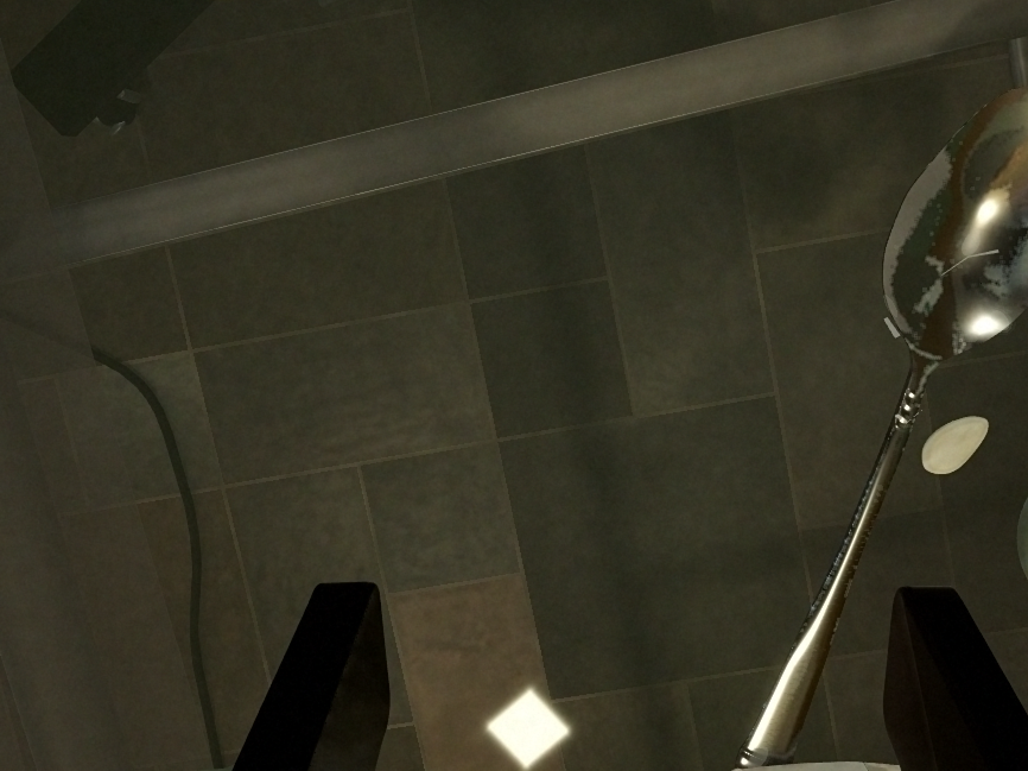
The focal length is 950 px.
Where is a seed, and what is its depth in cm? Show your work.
Location: (944, 442)
Edges: (926, 470), (979, 417)
Size in pixels = √((979 − 926)² + (470 − 417)²) = 75 px
Actual size ≈ 2.0 cm
Distance from the camera = focal length × actual size / size in pixels = 950 × 2.0 / 75 = 25.3 cm
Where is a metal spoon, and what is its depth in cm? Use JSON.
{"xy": [939, 292], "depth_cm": 25.1}
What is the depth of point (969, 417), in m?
0.26
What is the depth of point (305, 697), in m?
0.10
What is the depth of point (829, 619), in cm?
25.8
